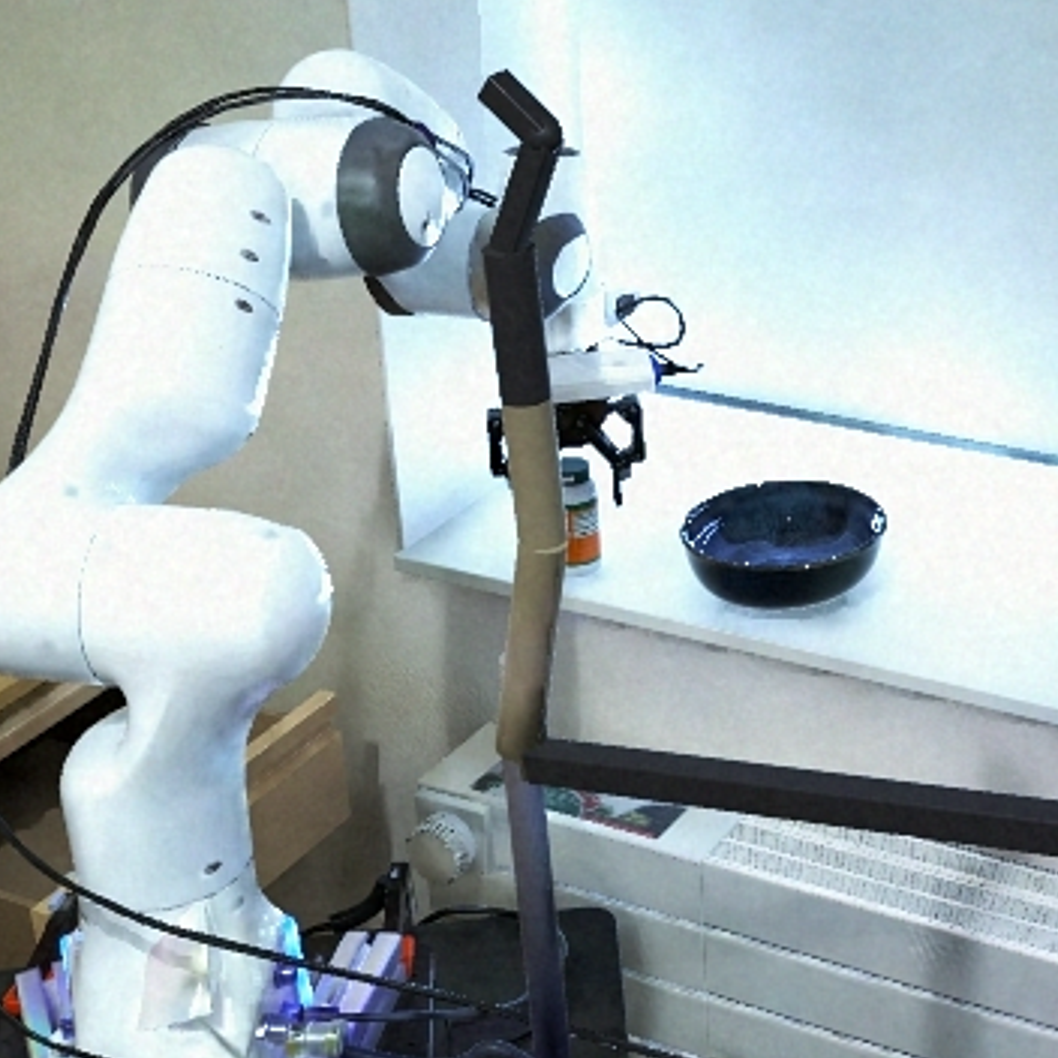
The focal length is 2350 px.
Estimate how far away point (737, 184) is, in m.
2.336
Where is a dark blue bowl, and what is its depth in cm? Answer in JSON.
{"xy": [773, 542], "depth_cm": 220.7}
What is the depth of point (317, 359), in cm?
221.4
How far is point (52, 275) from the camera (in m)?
2.340
